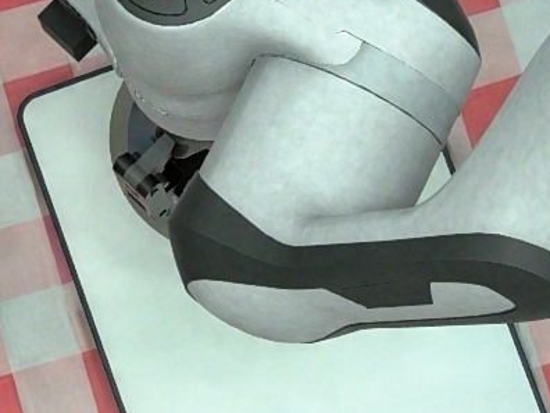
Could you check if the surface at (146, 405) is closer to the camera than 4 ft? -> nope
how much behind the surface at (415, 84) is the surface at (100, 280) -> 1.3 ft
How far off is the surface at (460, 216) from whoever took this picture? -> 4.3 ft
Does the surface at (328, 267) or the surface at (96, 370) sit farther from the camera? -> the surface at (96, 370)
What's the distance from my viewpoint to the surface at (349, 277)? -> 4.5 ft
